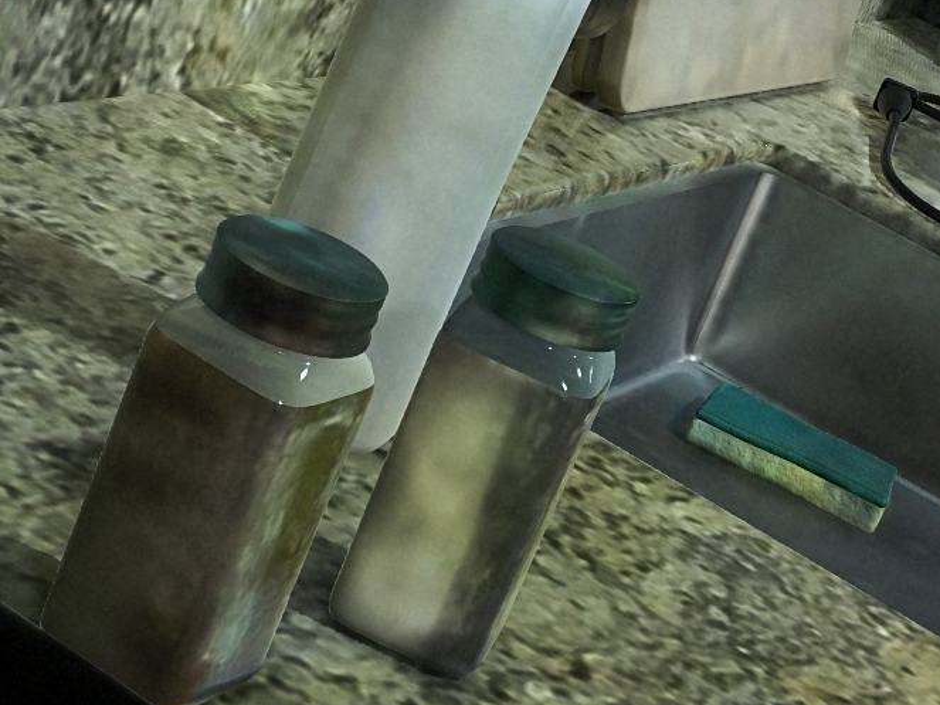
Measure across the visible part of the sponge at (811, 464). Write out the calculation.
Real span ~ 11.2 cm
Opposite edges: (699, 408), (887, 503)
Span in pixels = sqrt((887 - 699)**2 + (503 - 408)**2) = 211 px
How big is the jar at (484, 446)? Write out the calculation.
Real span ~ 12.3 cm
Opposite edges: (395, 650), (575, 241)
Span in pixels = sqrt((575 - 395)**2 + (650 - 241)**2) = 447 px
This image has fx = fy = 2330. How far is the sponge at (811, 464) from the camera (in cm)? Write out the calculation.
Depth = focal length * real span / span in pixels = 2330 * 11.2 / 211 = 123.7 cm
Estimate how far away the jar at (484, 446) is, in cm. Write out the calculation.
Depth = focal length * real span / span in pixels = 2330 * 12.3 / 447 = 64.1 cm
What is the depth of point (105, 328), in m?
0.766
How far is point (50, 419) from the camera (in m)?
0.692
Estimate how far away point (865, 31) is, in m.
1.797
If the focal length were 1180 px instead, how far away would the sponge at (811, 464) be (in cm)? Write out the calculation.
Depth = focal length * real span / span in pixels = 1180 * 11.2 / 211 = 62.6 cm
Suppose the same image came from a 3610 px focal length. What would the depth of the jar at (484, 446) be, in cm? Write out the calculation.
Depth = focal length * real span / span in pixels = 3610 * 12.3 / 447 = 99.3 cm
